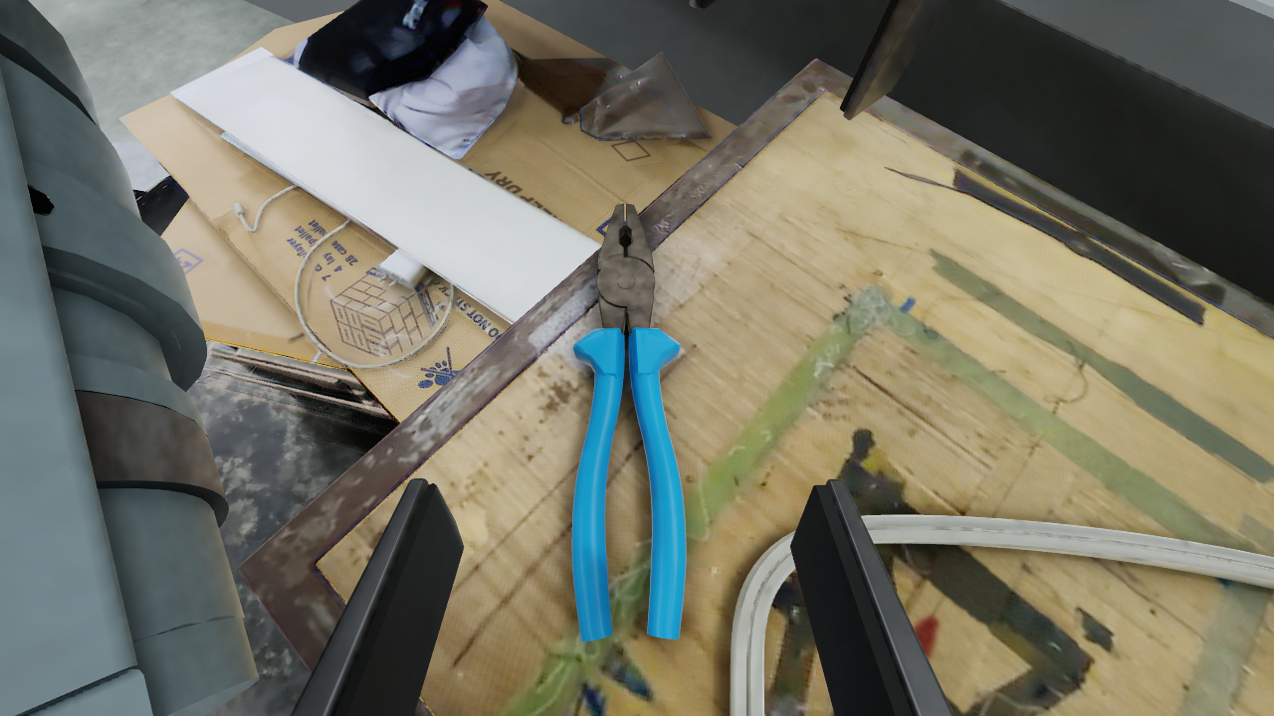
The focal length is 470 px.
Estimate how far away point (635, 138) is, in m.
0.622
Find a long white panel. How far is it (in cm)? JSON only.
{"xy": [439, 198], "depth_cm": 54.2}
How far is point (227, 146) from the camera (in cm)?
61.4
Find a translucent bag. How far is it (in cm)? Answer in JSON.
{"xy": [627, 102], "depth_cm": 61.0}
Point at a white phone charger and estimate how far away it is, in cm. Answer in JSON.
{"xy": [401, 261], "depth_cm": 51.9}
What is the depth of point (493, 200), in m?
0.536
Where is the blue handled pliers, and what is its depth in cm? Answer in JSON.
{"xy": [627, 276], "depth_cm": 24.5}
